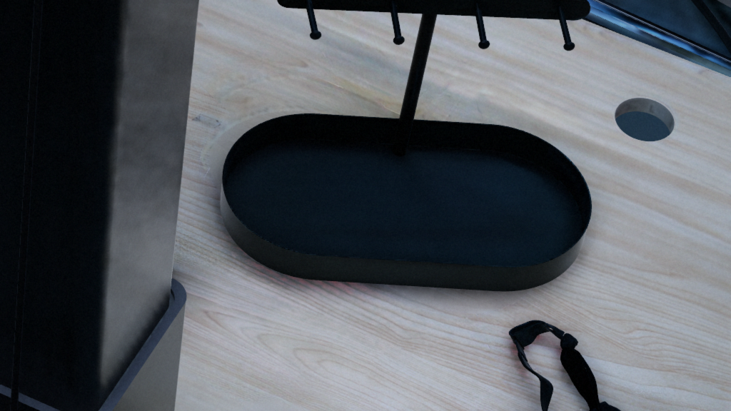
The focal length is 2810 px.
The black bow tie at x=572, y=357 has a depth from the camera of 7.1 ft.
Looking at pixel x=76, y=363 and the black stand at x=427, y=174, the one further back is the black stand at x=427, y=174.
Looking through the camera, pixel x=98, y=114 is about 5.2 ft away.
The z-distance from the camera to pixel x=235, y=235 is 7.3 ft.
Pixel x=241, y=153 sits 7.5 ft from the camera.
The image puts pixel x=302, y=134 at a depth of 7.6 ft.
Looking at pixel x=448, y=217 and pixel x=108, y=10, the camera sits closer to pixel x=108, y=10.
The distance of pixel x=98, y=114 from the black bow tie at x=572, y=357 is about 2.2 ft.
